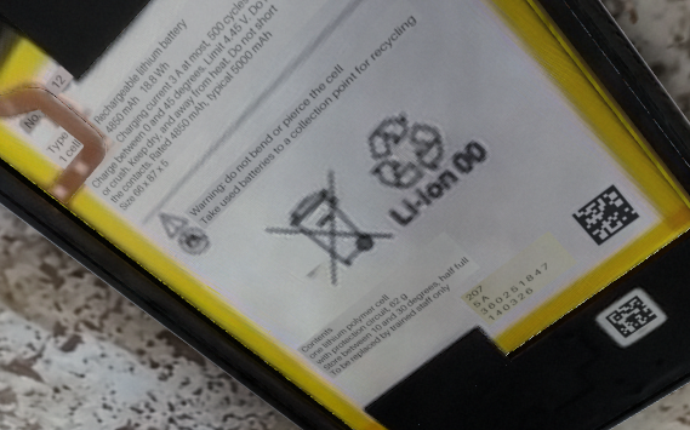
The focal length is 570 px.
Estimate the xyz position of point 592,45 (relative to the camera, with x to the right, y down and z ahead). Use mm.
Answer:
(28, -19, 64)

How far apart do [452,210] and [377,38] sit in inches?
0.94

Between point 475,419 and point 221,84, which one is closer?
point 221,84

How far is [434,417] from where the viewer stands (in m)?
0.089

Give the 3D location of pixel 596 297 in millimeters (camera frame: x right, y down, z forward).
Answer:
(35, 12, 79)

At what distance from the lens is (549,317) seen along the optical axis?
0.264 ft

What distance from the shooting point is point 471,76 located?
6.6 centimetres

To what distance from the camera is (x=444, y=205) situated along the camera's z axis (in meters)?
0.073

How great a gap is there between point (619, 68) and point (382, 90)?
0.091 ft

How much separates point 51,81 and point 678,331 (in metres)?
0.090

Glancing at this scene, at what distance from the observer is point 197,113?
2.70 inches

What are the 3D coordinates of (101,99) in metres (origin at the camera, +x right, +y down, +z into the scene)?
(-0.029, -0.014, 0.068)

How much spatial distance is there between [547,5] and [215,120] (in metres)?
0.041

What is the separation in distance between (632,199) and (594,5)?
25mm

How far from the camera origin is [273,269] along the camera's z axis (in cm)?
7.8

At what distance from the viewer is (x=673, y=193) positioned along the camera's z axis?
72 mm

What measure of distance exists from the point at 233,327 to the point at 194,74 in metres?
0.036

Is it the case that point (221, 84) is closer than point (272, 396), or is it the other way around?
point (221, 84)

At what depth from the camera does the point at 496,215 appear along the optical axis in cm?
7.4

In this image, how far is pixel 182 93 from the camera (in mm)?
68
